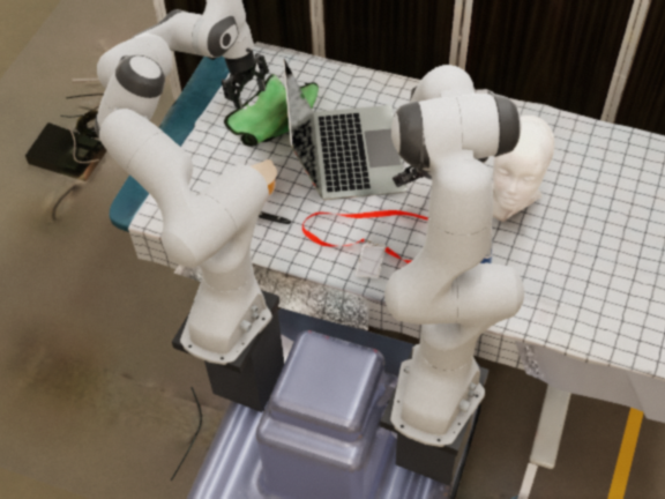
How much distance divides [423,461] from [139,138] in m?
1.00

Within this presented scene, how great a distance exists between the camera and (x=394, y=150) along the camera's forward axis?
97.36 inches

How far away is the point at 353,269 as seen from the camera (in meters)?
2.27

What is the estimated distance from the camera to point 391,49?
298.1 cm

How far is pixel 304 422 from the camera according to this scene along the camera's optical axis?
204.7 cm

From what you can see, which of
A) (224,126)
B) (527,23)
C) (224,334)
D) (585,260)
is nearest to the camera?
(224,334)

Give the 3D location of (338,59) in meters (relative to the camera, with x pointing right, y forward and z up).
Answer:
(0.020, 3.075, 0.608)

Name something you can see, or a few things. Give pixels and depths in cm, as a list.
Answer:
- red lanyard (308, 235): 232.6 cm
- card holder (370, 258): 227.5 cm
- grey laptop (340, 146): 248.8 cm

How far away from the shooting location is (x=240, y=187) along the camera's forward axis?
190.3 centimetres

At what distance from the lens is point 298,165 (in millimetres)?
2464

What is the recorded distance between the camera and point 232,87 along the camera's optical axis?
251.0 centimetres

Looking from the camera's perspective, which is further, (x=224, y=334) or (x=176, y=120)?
(x=176, y=120)

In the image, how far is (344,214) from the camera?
2.37m

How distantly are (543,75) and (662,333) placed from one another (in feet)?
3.50

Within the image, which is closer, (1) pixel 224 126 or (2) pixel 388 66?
(1) pixel 224 126

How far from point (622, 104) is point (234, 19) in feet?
4.16

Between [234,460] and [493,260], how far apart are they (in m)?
0.80

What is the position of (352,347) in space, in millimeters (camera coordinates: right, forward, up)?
(44, 2112, -214)
